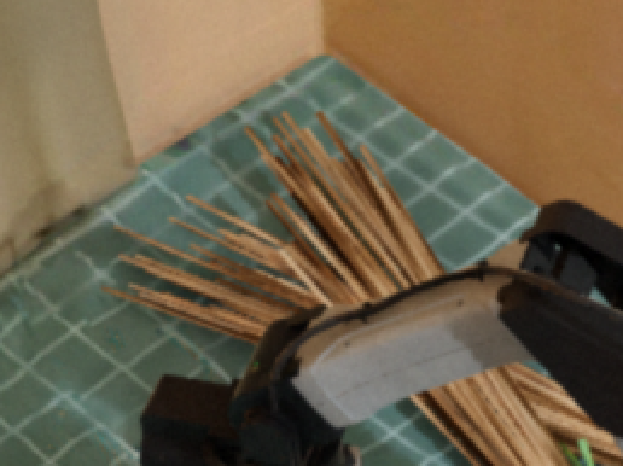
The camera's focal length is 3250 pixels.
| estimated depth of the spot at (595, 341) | 6 ft |
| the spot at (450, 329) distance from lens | 6 ft |
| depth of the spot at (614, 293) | 6 ft |
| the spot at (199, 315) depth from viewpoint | 8 ft |
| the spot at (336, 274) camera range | 8 ft |
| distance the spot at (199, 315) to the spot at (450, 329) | 2 ft |
